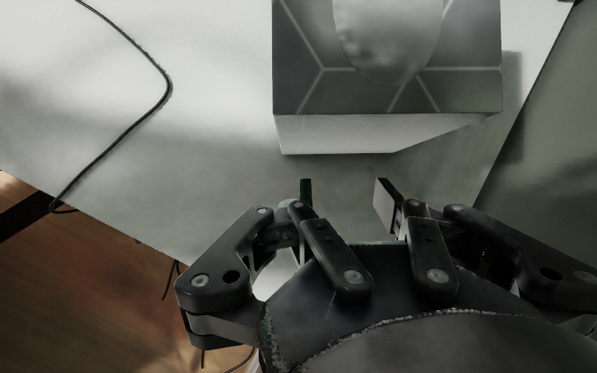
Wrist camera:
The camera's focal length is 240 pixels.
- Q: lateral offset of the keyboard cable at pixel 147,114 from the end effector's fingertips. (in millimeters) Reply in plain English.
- For the fingers to line up with the keyboard cable at pixel 147,114, the hand should shift 181 mm left.
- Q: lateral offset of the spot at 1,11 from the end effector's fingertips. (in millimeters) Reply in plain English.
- For the fingers to line up with the spot at 1,11, the hand should shift 326 mm left.
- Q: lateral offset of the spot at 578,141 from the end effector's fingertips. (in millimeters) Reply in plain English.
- For the fingers to line up with the spot at 578,141, the hand should shift 187 mm right.
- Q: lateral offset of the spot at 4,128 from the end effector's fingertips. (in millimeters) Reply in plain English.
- For the fingers to line up with the spot at 4,128, the hand should shift 320 mm left.
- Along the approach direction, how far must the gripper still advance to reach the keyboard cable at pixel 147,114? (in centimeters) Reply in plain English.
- Measured along the approach axis, the fingertips are short of the keyboard cable at pixel 147,114 by 9.0 cm.
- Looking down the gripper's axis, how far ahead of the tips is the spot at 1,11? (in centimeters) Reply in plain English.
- Measured along the approach axis, the fingertips are short of the spot at 1,11 by 13.1 cm.
